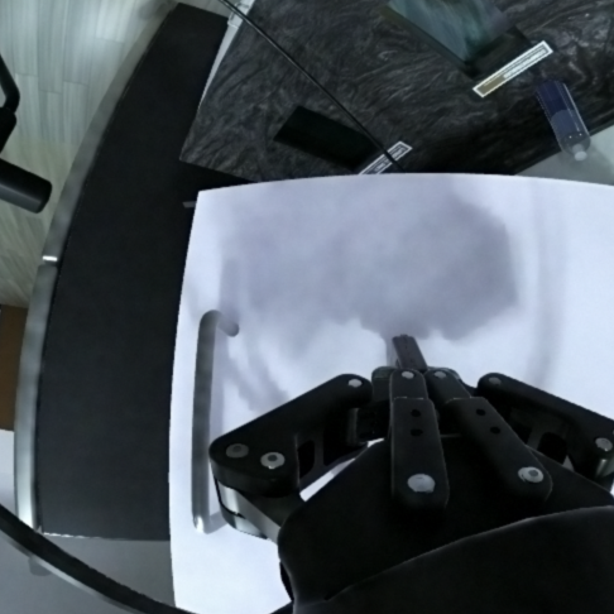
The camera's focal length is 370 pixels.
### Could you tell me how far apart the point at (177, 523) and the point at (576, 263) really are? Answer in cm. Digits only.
26.2

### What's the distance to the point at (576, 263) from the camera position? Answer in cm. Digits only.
16.9

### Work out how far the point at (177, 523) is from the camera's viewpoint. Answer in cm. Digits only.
16.6

